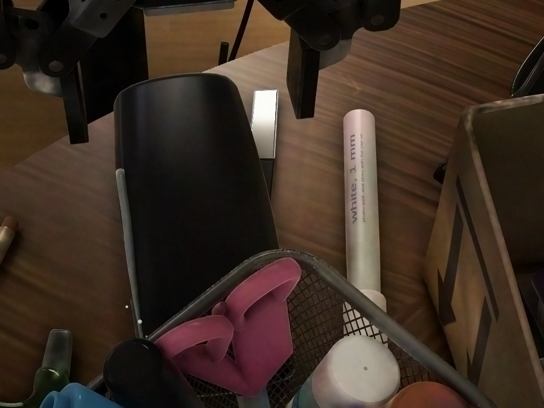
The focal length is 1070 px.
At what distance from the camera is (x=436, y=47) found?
21.55 inches

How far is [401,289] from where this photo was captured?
45.4cm

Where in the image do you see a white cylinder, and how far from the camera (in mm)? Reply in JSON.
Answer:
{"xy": [364, 272], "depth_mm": 440}

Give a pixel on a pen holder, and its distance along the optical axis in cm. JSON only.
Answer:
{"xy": [228, 287], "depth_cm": 32.1}

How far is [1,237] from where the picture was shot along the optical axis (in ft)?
1.486

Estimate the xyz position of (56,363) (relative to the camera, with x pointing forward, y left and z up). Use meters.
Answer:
(0.413, 0.084, -0.062)

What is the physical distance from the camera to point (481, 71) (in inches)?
21.18

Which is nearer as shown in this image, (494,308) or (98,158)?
(494,308)

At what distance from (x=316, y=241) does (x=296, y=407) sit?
142 millimetres

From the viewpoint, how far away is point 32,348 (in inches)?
16.88

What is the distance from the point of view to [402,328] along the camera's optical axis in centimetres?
31.3

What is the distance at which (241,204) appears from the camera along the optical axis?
436 millimetres

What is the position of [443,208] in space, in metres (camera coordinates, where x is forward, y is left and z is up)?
(0.410, -0.066, -0.002)

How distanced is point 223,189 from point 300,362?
7.7 cm

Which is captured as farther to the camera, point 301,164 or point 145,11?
point 301,164

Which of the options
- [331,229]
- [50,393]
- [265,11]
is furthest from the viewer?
[265,11]

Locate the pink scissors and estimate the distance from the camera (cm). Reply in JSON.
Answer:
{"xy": [251, 311], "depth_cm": 30.5}

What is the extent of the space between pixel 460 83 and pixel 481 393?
0.261 metres

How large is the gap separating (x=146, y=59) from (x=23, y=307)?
2.297 ft

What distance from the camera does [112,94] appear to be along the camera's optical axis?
1141mm
